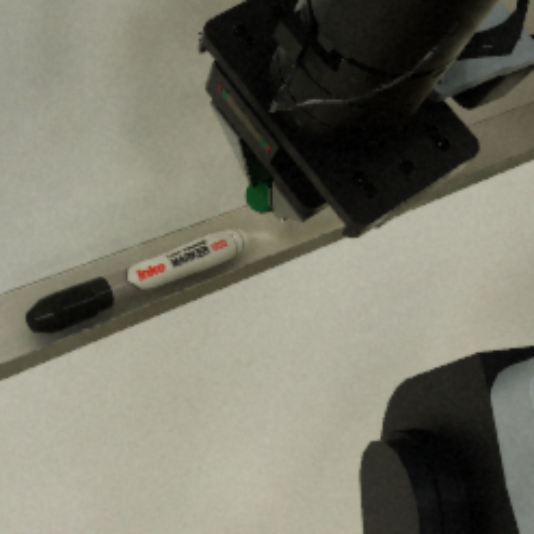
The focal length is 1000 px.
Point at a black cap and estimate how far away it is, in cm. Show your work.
Position in the image: (68, 308)
Edges: (26, 324), (96, 296)
Span in the image = sqrt((96 - 26)^2 + (324 - 296)^2) = 75 px
Real span: about 3.7 cm
Depth = focal length * real span / span in the image = 1000 * 3.7 / 75 = 49.3 cm
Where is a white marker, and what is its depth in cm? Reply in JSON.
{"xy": [217, 243], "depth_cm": 53.9}
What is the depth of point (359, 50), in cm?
32.0
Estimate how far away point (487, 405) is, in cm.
23.5
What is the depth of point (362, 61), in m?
0.324
